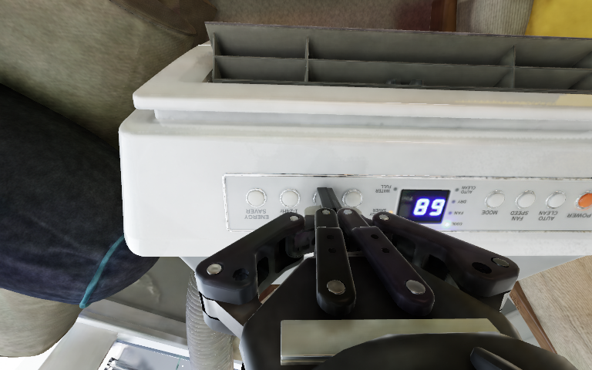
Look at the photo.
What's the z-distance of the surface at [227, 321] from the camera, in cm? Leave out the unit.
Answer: 7.9
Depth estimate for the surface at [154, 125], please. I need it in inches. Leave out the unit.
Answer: 6.3
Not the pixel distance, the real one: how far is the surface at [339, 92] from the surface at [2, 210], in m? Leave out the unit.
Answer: 0.275
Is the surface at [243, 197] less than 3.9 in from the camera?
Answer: No
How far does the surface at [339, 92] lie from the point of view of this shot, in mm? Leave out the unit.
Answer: 168
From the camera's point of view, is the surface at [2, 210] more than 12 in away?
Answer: No
